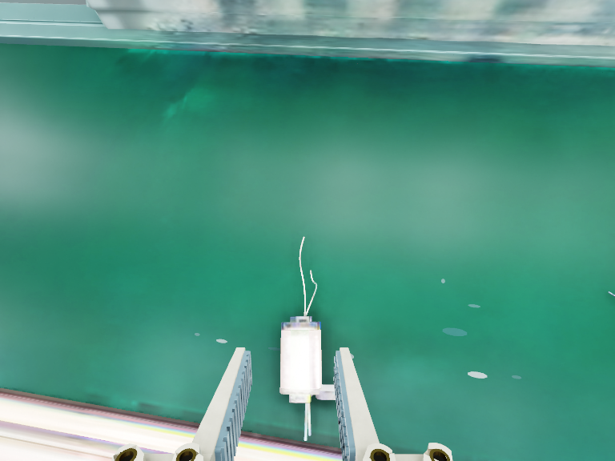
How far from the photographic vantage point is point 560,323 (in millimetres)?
204

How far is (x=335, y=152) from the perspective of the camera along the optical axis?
0.248 m

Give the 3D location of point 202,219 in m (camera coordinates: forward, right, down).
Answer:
(0.243, -0.079, -0.008)

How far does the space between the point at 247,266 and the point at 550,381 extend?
206mm

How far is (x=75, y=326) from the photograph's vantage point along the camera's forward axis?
0.231m

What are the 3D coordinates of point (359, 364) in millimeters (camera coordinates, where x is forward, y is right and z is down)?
(208, 34, 87)

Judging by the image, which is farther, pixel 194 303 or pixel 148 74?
pixel 148 74

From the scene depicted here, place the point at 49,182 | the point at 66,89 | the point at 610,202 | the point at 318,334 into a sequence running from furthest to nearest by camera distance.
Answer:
1. the point at 66,89
2. the point at 49,182
3. the point at 610,202
4. the point at 318,334

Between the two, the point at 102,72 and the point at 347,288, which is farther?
the point at 102,72

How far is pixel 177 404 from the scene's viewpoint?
8.33 inches

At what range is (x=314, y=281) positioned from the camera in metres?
0.224

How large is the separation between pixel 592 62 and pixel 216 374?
35.6 cm

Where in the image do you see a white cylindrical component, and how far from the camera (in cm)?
[302, 379], 19.0 cm

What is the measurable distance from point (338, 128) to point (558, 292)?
189 millimetres

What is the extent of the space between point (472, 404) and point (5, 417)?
30.0cm

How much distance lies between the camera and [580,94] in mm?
243

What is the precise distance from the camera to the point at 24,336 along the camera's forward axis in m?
0.232

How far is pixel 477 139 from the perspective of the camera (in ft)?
0.789
